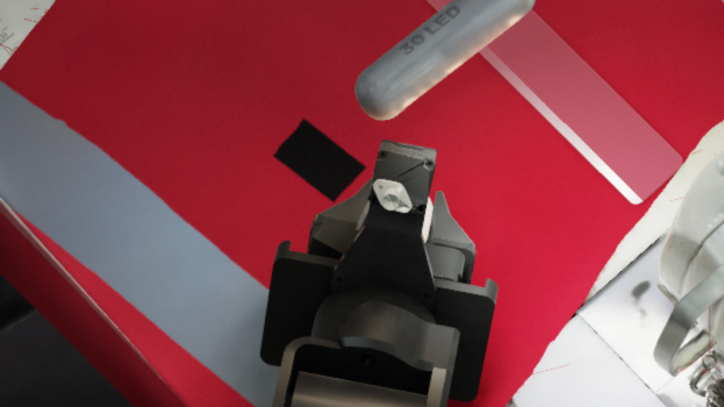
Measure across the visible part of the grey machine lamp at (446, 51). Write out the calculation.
True size ≈ 2.4 cm
Endpoints: (424, 23), (458, 67)
Size in pixels = sqrt((458 - 424)^2 + (67 - 23)^2) = 56 px
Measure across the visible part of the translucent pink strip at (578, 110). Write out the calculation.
True size ≈ 3.5 cm
Endpoints: (558, 131), (606, 82)
Size in pixels = sqrt((606 - 558)^2 + (131 - 82)^2) = 69 px
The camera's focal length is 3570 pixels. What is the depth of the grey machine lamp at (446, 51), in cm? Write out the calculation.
Depth = focal length * true size / size in pixels = 3570 * 2.4 / 56 = 153.0 cm
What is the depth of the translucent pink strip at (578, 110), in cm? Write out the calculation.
Depth = focal length * true size / size in pixels = 3570 * 3.5 / 69 = 181.1 cm
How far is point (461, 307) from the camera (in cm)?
161.6
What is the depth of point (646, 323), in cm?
173.2
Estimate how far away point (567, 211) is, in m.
1.750
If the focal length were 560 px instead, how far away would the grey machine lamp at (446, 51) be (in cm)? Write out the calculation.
Depth = focal length * true size / size in pixels = 560 * 2.4 / 56 = 24.0 cm
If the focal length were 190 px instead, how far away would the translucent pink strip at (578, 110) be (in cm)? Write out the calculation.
Depth = focal length * true size / size in pixels = 190 * 3.5 / 69 = 9.6 cm
